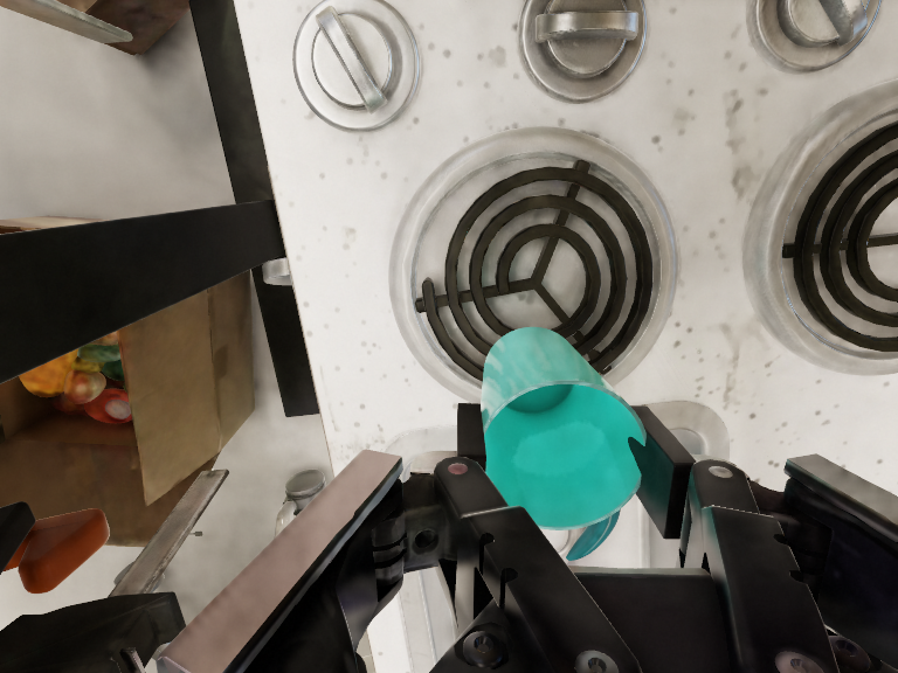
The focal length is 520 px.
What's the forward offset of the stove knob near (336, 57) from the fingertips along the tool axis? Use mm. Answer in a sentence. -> In the pointing direction, the distance still to close between the jaws and the stove knob near (336, 57) is 85 millimeters.
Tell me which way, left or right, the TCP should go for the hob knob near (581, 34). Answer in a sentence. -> To line up with the hob knob near (581, 34), the gripper must shift right.
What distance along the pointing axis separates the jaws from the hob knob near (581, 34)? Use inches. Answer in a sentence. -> The axial distance from the jaws to the hob knob near (581, 34) is 3.2 inches.
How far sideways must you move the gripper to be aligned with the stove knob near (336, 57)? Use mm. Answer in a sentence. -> The left-right offset of the stove knob near (336, 57) with respect to the end effector is 78 millimeters to the left.
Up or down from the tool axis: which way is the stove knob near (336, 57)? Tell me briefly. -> Move the gripper up.
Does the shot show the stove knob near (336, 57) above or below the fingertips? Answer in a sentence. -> The stove knob near (336, 57) appears above the fingertips in the shot.
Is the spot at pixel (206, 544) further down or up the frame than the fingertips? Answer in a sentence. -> In the frame, the spot at pixel (206, 544) appears further down.
